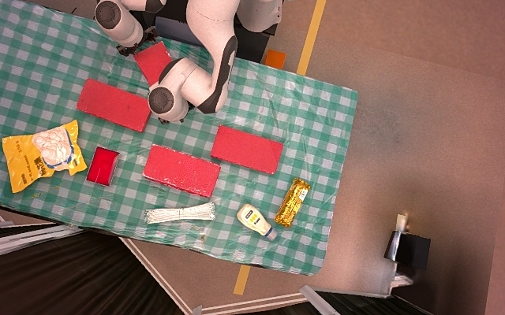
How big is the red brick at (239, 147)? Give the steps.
Real size ~ 23.4 cm
Edge pixels: (214, 140), (279, 160)
Apparent size = sqrt((279 - 214)**2 + (160 - 140)**2) = 68 px
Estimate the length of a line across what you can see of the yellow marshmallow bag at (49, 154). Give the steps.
Real size ~ 23.6 cm
Edge pixels: (8, 165), (79, 147)
Apparent size = sqrt((79 - 8)**2 + (165 - 147)**2) = 73 px
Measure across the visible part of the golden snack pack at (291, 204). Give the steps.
Real size ~ 17.7 cm
Edge pixels: (282, 225), (303, 180)
Apparent size = sqrt((303 - 282)**2 + (225 - 180)**2) = 50 px
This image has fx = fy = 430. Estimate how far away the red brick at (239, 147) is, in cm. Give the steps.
Depth = focal length * real size / apparent size = 430 * 23.4 / 68 = 148.0 cm
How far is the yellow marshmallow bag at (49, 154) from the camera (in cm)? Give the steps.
Depth = focal length * real size / apparent size = 430 * 23.6 / 73 = 139.0 cm
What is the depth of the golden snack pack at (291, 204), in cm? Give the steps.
Depth = focal length * real size / apparent size = 430 * 17.7 / 50 = 152.2 cm
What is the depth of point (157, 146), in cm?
142.7
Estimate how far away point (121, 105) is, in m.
1.472
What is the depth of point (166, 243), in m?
1.490
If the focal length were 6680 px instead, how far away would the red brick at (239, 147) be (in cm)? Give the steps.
Depth = focal length * real size / apparent size = 6680 * 23.4 / 68 = 2298.7 cm
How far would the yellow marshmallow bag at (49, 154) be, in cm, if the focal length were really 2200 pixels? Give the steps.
Depth = focal length * real size / apparent size = 2200 * 23.6 / 73 = 711.2 cm
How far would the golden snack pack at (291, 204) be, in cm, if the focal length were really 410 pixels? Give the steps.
Depth = focal length * real size / apparent size = 410 * 17.7 / 50 = 145.1 cm
